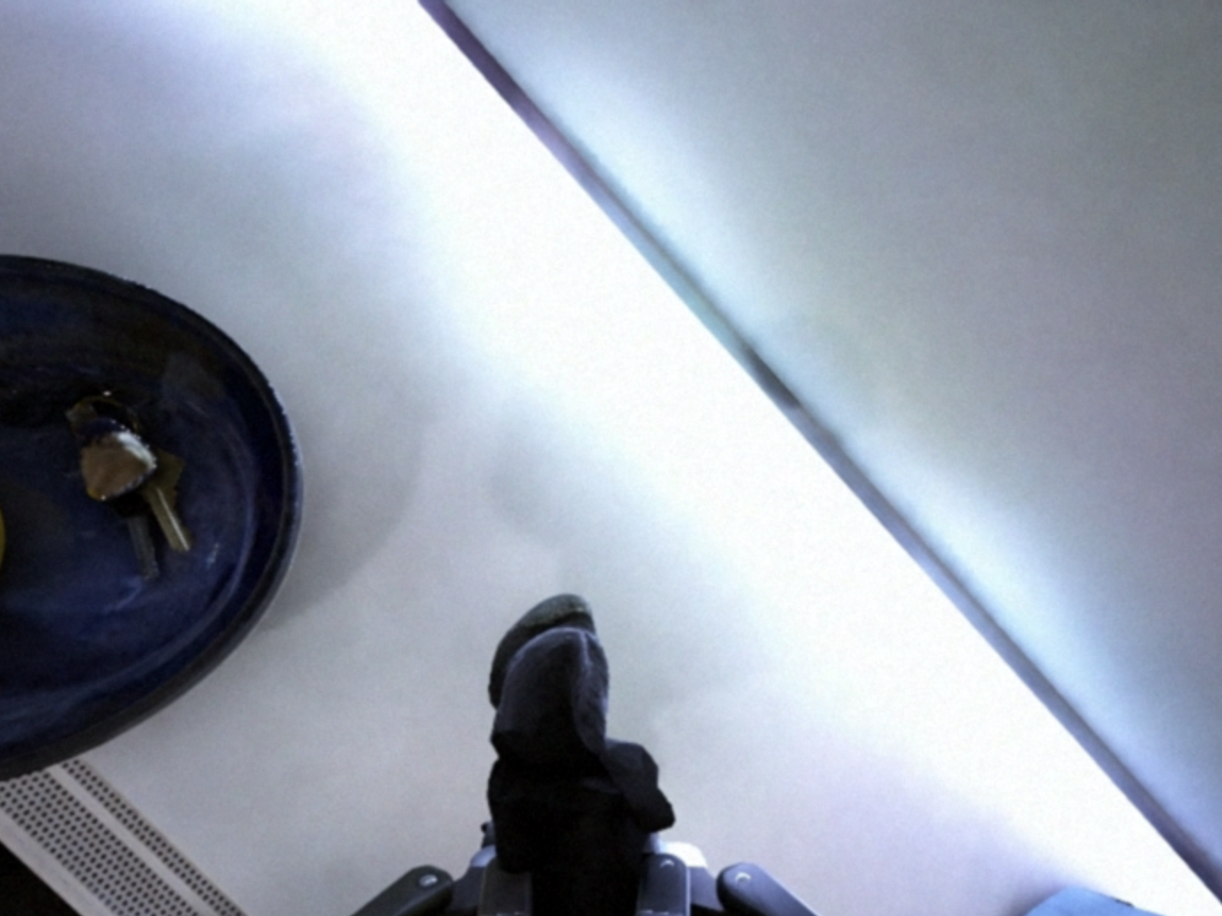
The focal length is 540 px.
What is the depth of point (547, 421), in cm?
34.0
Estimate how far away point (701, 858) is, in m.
0.146
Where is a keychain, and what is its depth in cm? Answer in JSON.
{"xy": [108, 462], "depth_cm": 22.8}
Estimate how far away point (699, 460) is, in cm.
37.5
